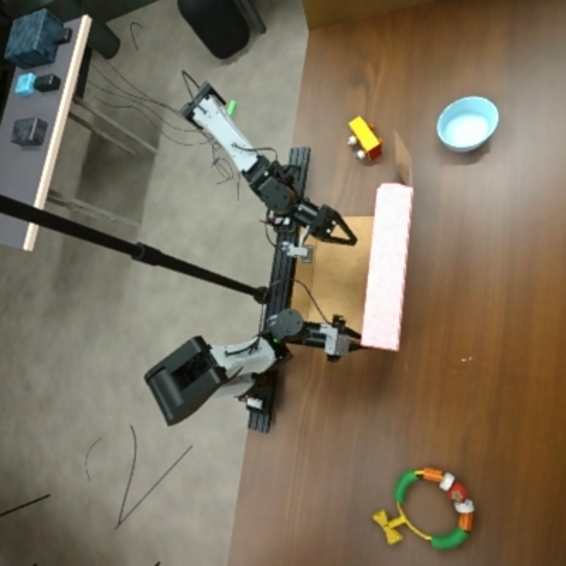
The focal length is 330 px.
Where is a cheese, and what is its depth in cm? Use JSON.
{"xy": [370, 139], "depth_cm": 85.3}
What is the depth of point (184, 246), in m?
2.143
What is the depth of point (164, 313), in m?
2.134
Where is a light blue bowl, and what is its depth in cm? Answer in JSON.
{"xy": [457, 129], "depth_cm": 80.7}
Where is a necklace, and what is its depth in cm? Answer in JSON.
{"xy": [394, 534], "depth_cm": 73.3}
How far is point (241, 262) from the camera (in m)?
1.938
